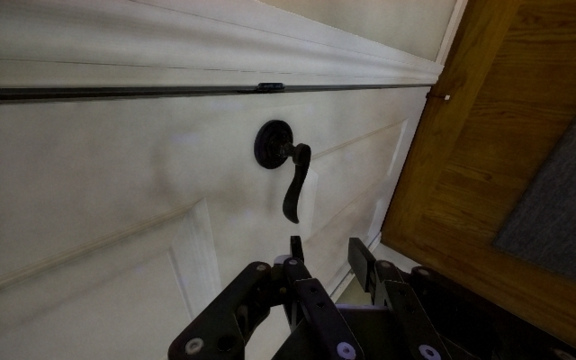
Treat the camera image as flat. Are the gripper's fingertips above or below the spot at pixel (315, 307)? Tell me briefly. In the camera image, the gripper's fingertips are above the spot at pixel (315, 307).
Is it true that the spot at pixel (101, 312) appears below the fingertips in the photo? Yep.
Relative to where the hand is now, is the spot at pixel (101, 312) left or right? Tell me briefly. That's left.
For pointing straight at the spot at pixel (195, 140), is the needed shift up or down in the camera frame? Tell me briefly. Move up in the image.
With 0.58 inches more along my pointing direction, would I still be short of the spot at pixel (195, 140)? Yep
